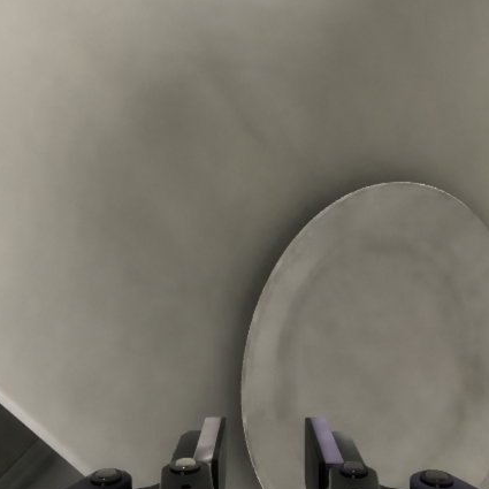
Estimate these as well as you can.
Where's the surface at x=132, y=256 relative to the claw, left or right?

Measured against the claw, the surface at x=132, y=256 lies left.

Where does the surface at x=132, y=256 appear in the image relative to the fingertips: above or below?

The surface at x=132, y=256 appears above the fingertips in the image.

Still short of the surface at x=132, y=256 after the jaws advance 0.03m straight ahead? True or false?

True

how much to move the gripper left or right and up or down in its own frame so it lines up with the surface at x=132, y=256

Shift 0.054m left and 0.059m up.

